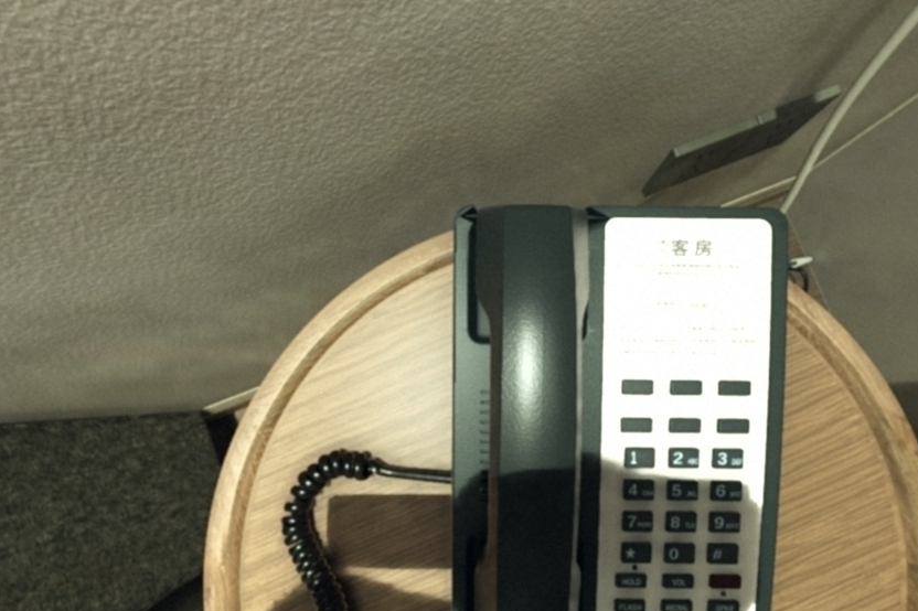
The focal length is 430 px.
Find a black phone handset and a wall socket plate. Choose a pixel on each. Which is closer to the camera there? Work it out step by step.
Black phone handset: pixel (532, 555), depth ≈ 15.9 cm
Wall socket plate: pixel (764, 127), depth ≈ 41.3 cm
Depths: 15.9 < 41.3
Closer to the camera: black phone handset
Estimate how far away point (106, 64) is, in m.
0.143
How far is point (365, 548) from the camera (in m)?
0.233
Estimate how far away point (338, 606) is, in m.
0.221
